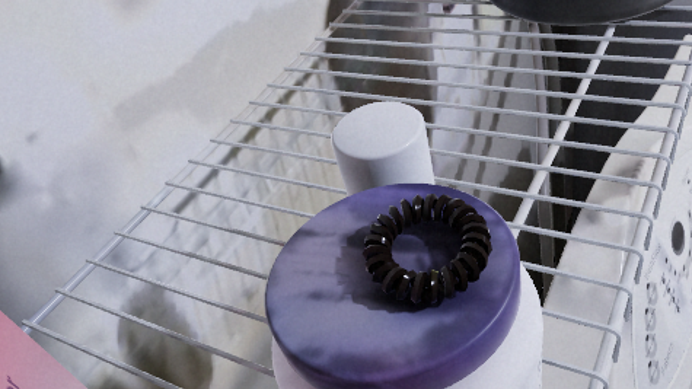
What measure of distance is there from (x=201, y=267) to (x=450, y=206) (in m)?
0.321

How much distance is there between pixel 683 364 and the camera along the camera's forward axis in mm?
518

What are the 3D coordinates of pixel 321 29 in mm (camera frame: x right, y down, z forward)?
(-22, -153, 556)

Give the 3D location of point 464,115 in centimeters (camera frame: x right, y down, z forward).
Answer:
(18.6, -12.2, 90.6)

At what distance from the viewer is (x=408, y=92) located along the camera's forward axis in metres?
0.731

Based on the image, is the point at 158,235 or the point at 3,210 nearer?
the point at 3,210

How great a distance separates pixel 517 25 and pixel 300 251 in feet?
3.145

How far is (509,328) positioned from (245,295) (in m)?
0.376

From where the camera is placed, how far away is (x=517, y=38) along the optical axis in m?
1.068

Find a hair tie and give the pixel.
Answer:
[466, 261]

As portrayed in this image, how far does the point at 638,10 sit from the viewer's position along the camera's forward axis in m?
0.427

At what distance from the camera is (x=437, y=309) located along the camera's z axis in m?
0.180

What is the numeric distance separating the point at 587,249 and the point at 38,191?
1.388 feet

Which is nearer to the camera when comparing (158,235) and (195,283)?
(158,235)

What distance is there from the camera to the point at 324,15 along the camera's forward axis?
0.557m

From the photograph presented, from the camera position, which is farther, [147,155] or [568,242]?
[568,242]

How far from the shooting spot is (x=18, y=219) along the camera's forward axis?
0.345 metres

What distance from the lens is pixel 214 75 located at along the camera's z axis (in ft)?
1.488
